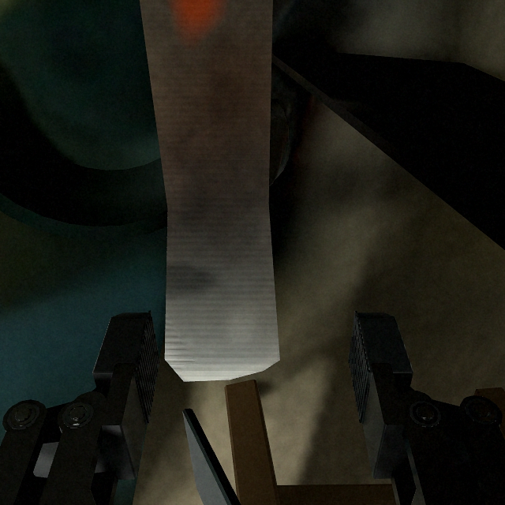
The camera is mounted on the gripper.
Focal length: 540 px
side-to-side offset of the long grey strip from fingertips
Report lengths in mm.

left 14 mm

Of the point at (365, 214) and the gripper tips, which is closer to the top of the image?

the point at (365, 214)

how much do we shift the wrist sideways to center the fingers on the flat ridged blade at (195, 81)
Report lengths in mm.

left 13 mm

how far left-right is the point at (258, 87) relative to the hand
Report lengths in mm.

right 1 mm

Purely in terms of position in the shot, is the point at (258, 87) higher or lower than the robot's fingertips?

higher

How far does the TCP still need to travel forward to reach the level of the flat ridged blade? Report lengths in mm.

~26 mm

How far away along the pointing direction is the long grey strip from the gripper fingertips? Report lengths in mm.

~11 mm

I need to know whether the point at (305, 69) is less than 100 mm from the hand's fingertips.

no

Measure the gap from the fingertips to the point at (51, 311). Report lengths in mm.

~87 mm

